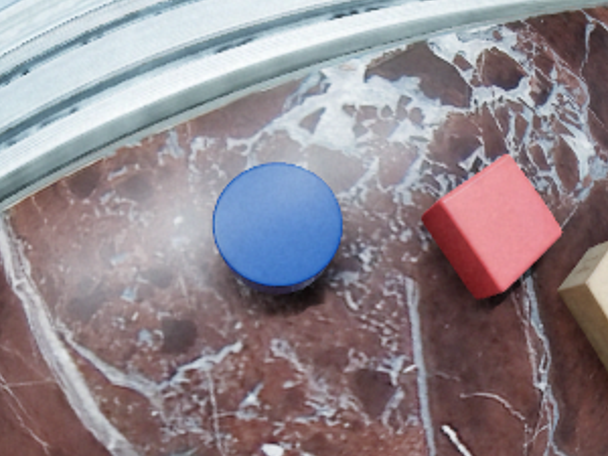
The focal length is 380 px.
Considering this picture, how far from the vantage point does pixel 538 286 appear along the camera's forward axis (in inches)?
4.10

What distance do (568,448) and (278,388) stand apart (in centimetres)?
9.6

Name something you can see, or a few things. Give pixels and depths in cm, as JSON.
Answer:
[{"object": "blue round block", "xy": [296, 244], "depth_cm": 8.7}, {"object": "red block", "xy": [479, 217], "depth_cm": 9.3}]

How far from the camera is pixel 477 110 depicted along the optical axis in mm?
121

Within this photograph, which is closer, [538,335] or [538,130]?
[538,335]

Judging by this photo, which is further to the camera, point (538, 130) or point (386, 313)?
point (538, 130)

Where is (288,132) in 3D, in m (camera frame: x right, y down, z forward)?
(-0.005, -0.028, 0.111)

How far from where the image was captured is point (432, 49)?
5.00 inches

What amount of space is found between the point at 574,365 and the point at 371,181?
0.297 feet

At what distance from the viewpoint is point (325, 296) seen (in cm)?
9.9

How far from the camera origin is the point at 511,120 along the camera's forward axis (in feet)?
0.398

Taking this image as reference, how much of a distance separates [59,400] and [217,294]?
0.056 metres

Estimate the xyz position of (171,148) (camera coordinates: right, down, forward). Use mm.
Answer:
(-39, -23, 107)

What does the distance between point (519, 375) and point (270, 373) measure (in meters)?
0.072

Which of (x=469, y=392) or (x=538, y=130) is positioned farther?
(x=538, y=130)

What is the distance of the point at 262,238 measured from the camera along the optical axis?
8.7 centimetres

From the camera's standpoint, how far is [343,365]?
94mm

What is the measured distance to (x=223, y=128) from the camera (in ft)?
0.361
